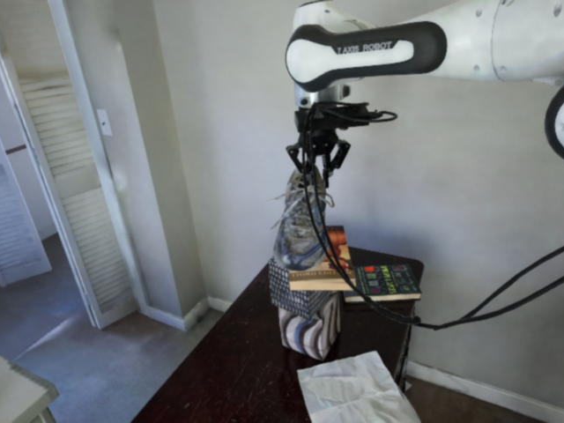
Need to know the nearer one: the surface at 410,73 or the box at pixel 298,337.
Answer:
The surface at 410,73
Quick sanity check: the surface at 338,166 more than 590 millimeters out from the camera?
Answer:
Yes
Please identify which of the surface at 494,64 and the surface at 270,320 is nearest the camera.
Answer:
The surface at 494,64
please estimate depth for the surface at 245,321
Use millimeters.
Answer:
~1099 millimeters
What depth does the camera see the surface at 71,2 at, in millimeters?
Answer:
~1553 millimeters
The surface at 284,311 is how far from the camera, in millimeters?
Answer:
~943 millimeters
